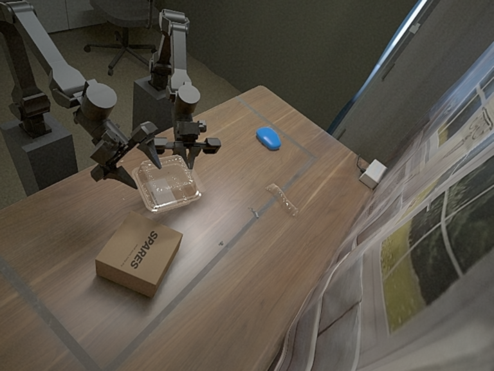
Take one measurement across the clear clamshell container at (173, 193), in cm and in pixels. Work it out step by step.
Actual size ~ 15.7 cm
Edge pixels: (139, 192), (196, 172)
Size in the image = sqrt((196 - 139)**2 + (192 - 172)**2) = 60 px
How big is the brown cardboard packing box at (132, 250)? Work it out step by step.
Actual size ~ 15.5 cm
Edge pixels: (109, 240), (169, 267)
Size in the image = sqrt((169 - 109)**2 + (267 - 240)**2) = 66 px
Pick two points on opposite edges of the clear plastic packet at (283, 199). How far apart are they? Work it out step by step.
Actual size ~ 14.7 cm
Edge pixels: (269, 185), (297, 214)
Size in the image = sqrt((297 - 269)**2 + (214 - 185)**2) = 40 px
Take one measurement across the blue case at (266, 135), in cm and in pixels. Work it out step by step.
Actual size ~ 11.6 cm
Edge pixels: (259, 128), (279, 147)
Size in the image = sqrt((279 - 259)**2 + (147 - 128)**2) = 28 px
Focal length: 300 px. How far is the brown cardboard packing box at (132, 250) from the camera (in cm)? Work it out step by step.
Distance = focal length * actual size / size in the image = 300 * 15.5 / 66 = 70.5 cm
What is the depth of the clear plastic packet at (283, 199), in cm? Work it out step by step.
Distance = focal length * actual size / size in the image = 300 * 14.7 / 40 = 110.2 cm
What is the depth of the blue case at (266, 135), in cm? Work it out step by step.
Distance = focal length * actual size / size in the image = 300 * 11.6 / 28 = 124.3 cm
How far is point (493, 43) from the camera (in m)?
1.10
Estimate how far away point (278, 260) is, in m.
0.92
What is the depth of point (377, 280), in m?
0.43
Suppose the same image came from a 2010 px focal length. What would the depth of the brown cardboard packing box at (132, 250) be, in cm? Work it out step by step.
Distance = focal length * actual size / size in the image = 2010 * 15.5 / 66 = 472.0 cm
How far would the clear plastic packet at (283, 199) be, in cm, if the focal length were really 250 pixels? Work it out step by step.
Distance = focal length * actual size / size in the image = 250 * 14.7 / 40 = 91.9 cm
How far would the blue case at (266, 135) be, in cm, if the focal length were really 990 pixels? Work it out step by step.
Distance = focal length * actual size / size in the image = 990 * 11.6 / 28 = 410.1 cm
